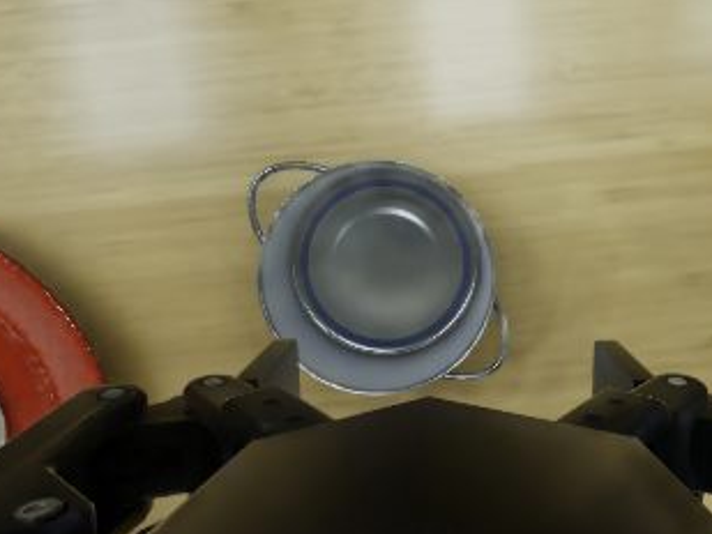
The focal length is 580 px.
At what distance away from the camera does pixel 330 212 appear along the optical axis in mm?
339

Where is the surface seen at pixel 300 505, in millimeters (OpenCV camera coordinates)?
(-3, 16, 40)

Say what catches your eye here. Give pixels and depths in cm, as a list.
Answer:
- silver pot [381,309]: 34.3 cm

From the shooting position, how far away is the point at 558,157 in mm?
319

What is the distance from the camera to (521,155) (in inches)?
12.66

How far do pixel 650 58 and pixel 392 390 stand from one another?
23.2cm

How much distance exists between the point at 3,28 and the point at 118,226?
0.12 meters

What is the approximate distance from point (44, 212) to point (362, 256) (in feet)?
0.60

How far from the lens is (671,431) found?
9.9 cm

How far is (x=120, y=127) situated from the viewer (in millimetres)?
348

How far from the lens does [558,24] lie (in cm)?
30.8

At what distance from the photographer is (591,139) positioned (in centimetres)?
31.5

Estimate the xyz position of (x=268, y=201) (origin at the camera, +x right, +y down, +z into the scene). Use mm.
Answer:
(-49, -38, 344)

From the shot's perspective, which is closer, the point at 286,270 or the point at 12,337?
the point at 286,270

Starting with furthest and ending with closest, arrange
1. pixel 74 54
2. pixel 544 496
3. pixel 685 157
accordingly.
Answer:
pixel 74 54 > pixel 685 157 > pixel 544 496

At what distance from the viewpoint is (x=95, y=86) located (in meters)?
0.35

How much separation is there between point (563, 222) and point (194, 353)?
23.0cm

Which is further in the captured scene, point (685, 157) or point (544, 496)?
point (685, 157)
